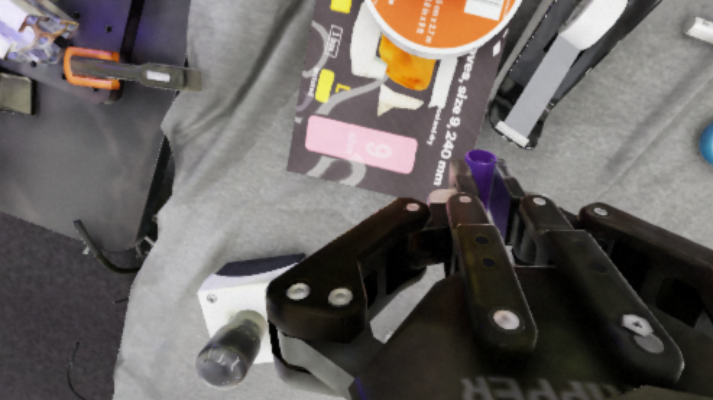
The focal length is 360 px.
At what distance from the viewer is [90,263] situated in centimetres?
130.0

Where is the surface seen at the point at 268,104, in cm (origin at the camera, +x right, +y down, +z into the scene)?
(-7.1, -8.3, 31.7)

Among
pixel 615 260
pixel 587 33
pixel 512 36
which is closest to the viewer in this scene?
pixel 615 260

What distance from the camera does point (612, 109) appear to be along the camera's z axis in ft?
0.907

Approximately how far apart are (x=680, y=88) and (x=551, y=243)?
0.291 m

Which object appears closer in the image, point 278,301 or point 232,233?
point 278,301

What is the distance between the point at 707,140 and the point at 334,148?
12.01 inches

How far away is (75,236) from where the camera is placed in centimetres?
38.8

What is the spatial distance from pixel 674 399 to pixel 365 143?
233mm

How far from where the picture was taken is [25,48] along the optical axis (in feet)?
0.956

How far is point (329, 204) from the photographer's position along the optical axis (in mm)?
341

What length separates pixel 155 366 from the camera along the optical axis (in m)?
0.424

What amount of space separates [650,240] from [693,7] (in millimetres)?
288

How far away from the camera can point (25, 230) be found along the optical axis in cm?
129.7

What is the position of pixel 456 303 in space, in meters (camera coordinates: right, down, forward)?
(0.024, 0.024, 0.084)

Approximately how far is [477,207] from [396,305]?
26.7cm

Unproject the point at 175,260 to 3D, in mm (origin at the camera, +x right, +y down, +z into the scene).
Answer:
(-166, 54, 381)

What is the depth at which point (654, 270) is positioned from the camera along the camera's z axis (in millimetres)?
96

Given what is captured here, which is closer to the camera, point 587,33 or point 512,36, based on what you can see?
point 587,33

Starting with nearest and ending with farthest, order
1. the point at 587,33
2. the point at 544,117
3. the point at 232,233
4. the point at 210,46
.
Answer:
1. the point at 587,33
2. the point at 544,117
3. the point at 210,46
4. the point at 232,233

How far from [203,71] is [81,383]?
1.574 m

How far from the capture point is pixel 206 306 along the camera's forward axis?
32.4cm

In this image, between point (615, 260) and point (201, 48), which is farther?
point (201, 48)
